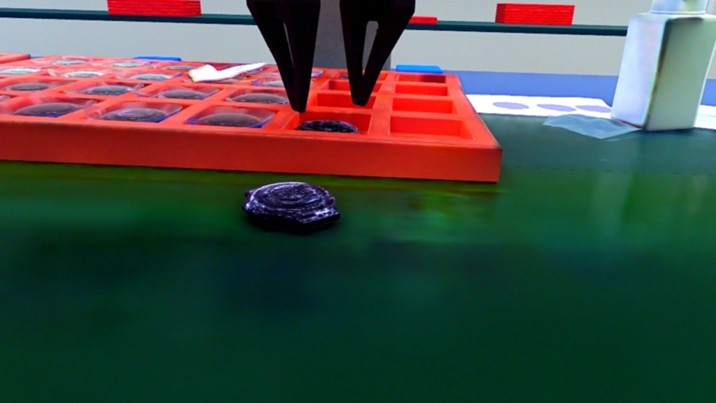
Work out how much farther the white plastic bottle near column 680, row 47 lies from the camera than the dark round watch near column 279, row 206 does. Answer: ~194 mm.
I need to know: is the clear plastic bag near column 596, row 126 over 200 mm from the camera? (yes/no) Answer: Yes.
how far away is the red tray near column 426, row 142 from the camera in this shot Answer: ~318 mm.
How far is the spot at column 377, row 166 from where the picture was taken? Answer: ~322 mm.
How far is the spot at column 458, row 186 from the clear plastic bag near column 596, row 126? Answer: ~207 mm.
